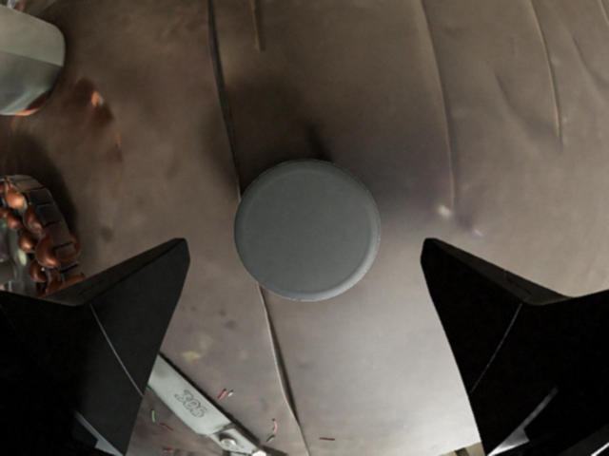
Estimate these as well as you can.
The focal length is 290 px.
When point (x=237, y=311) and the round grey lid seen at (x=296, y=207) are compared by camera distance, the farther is point (x=237, y=311).
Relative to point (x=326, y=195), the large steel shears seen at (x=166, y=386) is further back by 79 millimetres.
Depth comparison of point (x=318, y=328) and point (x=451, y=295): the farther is point (x=318, y=328).
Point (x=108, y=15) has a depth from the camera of 136 millimetres.
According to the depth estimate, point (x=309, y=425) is 216 millimetres from the camera.
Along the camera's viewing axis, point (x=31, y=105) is 135 millimetres out.
